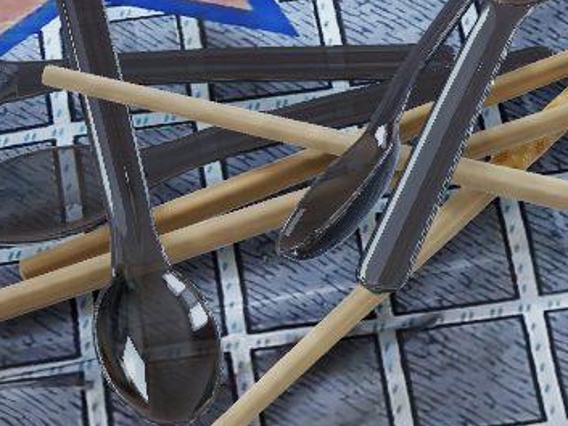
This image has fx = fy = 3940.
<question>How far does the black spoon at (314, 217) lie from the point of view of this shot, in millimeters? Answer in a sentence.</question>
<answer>Measured from the camera, the black spoon at (314, 217) is 1075 mm away.</answer>
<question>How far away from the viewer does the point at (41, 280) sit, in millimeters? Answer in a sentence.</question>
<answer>In camera coordinates, the point at (41, 280) has a depth of 1078 mm.</answer>
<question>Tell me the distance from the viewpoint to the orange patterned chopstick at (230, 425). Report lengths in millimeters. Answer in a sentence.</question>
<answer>The photo places the orange patterned chopstick at (230, 425) at a depth of 1044 mm.</answer>
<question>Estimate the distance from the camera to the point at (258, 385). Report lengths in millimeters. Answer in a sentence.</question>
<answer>The point at (258, 385) lies at roughly 1052 mm from the camera.</answer>
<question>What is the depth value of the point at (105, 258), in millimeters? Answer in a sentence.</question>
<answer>Measured from the camera, the point at (105, 258) is 1081 mm away.</answer>
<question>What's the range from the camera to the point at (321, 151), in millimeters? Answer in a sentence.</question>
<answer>The estimated depth of the point at (321, 151) from the camera is 1103 mm.</answer>
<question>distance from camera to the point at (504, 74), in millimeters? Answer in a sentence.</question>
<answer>The distance between the lens and the point at (504, 74) is 1118 mm.</answer>
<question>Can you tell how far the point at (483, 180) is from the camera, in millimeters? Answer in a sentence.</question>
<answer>In this image, the depth of the point at (483, 180) is roughly 1085 mm.</answer>
